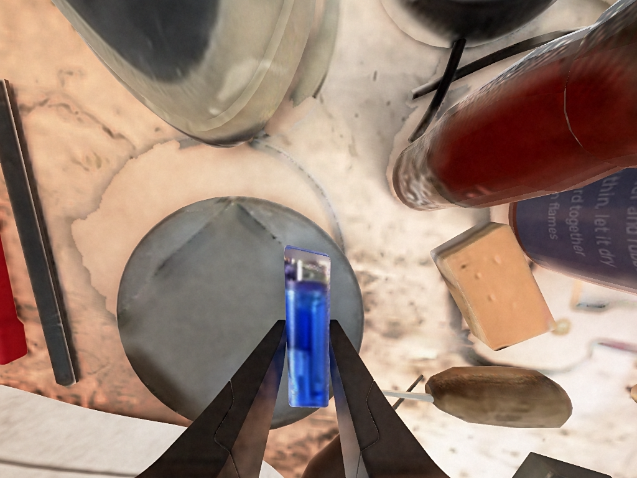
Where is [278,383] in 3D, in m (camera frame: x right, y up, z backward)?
(-0.017, -0.062, -0.081)

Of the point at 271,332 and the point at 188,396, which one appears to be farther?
the point at 188,396

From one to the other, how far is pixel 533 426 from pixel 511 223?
100 millimetres

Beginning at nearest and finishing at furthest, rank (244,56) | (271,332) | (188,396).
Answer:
(244,56) → (271,332) → (188,396)

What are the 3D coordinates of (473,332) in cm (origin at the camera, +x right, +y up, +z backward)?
(8.9, -5.4, -10.9)

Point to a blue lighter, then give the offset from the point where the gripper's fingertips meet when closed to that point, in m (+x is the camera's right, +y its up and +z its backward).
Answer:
[315,275], offset (0.005, 0.028, 0.010)

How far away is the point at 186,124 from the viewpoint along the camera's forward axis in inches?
2.99

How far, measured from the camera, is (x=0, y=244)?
10.7 cm

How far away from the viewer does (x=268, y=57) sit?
0.066 m

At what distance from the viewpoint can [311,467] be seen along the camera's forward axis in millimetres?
109

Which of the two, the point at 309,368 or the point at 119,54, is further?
the point at 309,368

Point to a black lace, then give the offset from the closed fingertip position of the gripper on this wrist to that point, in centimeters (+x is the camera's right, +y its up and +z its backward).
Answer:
[537,40], offset (11.0, 13.9, 0.8)

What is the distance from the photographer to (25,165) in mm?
102

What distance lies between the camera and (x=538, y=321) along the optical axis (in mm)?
98

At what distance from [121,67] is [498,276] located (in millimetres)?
180

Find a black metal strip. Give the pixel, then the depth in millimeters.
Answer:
(50,323), 112 millimeters

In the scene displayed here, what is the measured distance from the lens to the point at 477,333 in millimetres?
106

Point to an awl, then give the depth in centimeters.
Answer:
(530, 401), 9.2 centimeters

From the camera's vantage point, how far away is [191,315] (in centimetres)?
10.3

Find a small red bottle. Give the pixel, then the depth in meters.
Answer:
[573,94], 0.033 meters

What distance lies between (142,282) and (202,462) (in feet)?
0.306

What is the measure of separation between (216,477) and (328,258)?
6.7cm

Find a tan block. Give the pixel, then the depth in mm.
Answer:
(502, 306), 97 mm
